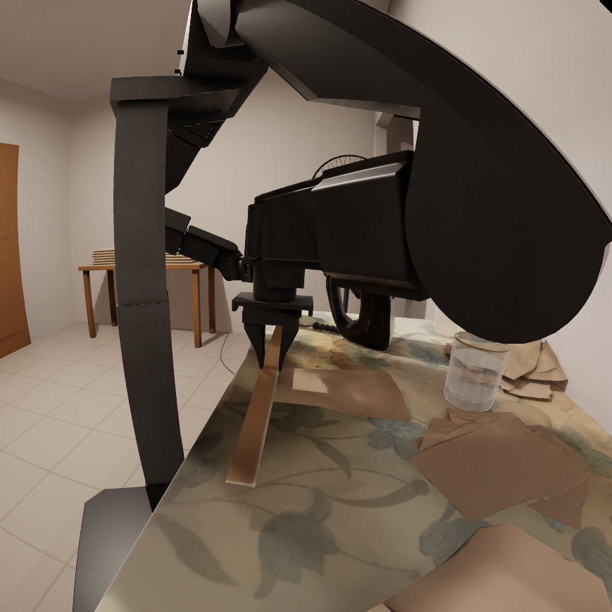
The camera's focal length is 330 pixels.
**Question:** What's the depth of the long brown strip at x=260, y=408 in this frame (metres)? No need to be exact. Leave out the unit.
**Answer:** 0.34

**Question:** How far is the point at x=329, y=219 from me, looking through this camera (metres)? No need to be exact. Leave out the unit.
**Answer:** 0.21

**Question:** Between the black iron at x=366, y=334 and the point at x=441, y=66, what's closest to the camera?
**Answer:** point at x=441, y=66

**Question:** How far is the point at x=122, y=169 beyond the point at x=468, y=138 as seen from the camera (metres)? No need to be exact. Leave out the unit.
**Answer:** 0.24

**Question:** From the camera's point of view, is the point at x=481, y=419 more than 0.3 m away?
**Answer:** Yes.

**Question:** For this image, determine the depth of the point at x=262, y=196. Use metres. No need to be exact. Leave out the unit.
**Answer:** 0.33

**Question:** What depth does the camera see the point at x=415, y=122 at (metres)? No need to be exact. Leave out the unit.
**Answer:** 1.48

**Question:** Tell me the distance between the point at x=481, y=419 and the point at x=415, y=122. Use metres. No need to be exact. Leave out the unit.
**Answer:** 1.59

